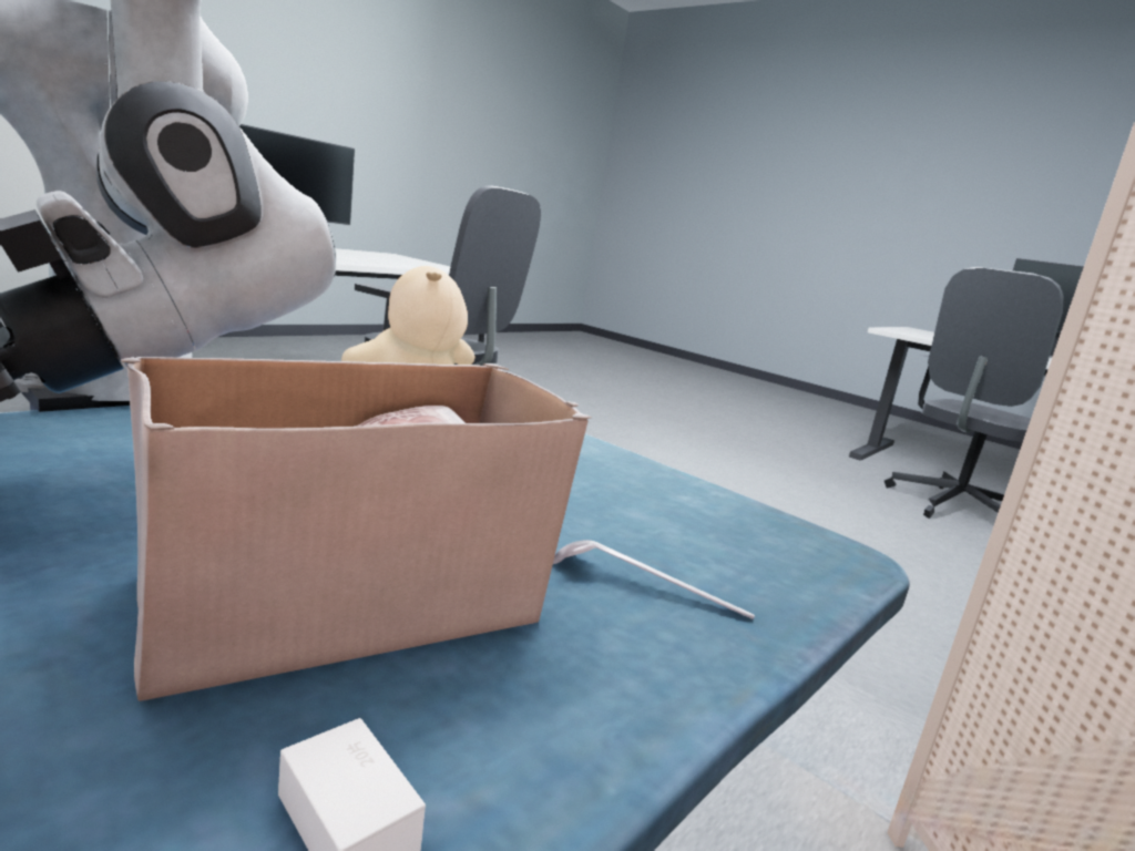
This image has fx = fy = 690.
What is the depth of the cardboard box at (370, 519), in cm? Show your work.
Physical span ≈ 23.0 cm
Endpoints: (137, 529), (565, 511)
Span in pixels = √((565 - 137)² + (529 - 511)²) = 428 px
Depth = focal length · physical span / span in pixels = 690 · 23.0 / 428 = 37.1 cm
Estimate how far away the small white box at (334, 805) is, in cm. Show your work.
Physical span ≈ 4.8 cm
Endpoints: (293, 822), (405, 777)
Span in pixels = √((405 - 293)² + (822 - 777)²) = 121 px
Depth = focal length · physical span / span in pixels = 690 · 4.8 / 121 = 27.4 cm
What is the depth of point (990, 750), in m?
1.088
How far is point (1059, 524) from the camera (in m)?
1.012
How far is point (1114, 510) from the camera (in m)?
0.926
